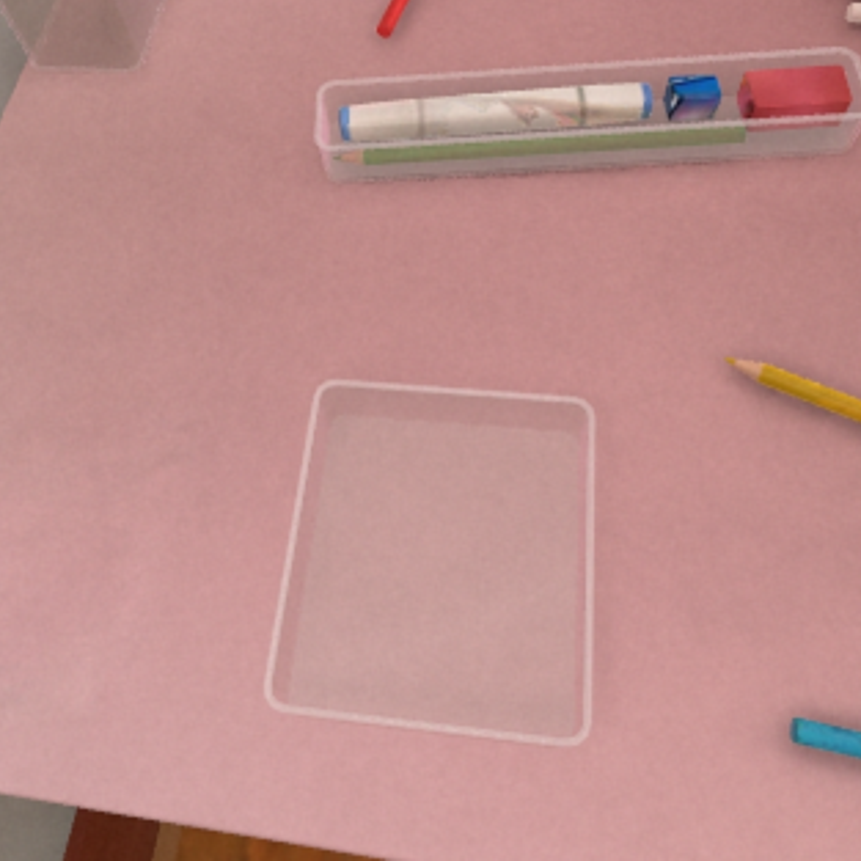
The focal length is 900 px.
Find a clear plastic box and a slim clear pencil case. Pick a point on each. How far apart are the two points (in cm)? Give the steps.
Clear plastic box: at (469, 631), depth: about 29.2 cm
Slim clear pencil case: at (625, 149), depth: about 36.9 cm
Gap in the image plane: about 18.7 cm
Depth gap = 36.9 - 29.2 = 7.7 cm
Distance = sqrt(gap in the image plane^2 + depth gap^2) = sqrt(18.7^2 + 7.7^2) = 20.2 cm
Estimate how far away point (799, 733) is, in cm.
26.5
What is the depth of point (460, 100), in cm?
37.8
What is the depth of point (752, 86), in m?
0.368
